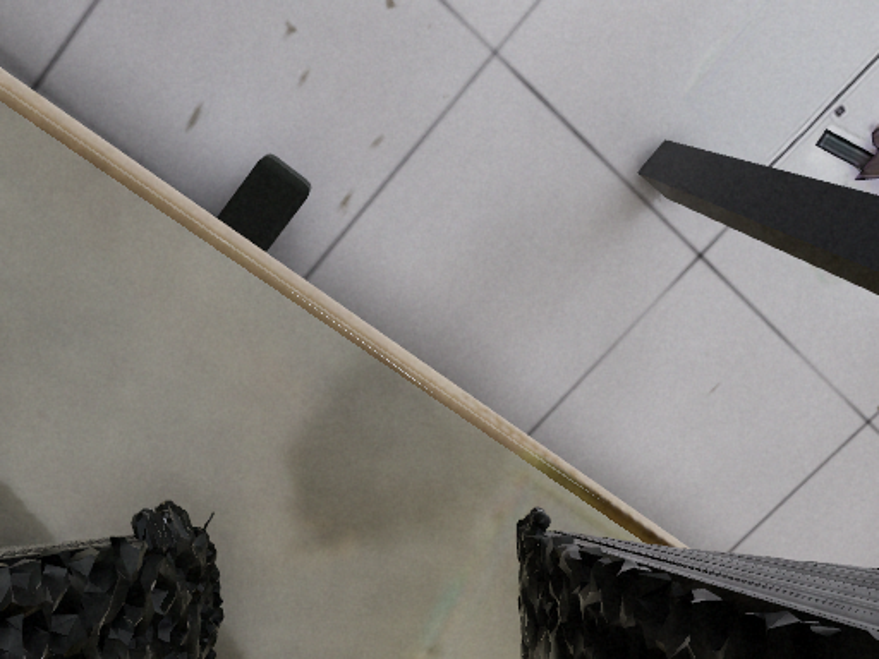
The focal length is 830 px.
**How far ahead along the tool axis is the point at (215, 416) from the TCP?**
0.9 centimetres

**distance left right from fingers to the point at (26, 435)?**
left: 4.2 centimetres

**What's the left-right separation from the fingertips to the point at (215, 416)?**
left: 1.9 centimetres

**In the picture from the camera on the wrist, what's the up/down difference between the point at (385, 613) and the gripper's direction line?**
down: 1.3 centimetres

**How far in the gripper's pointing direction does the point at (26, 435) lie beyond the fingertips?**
0.7 centimetres

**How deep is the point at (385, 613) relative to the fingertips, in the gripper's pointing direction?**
1.5 centimetres

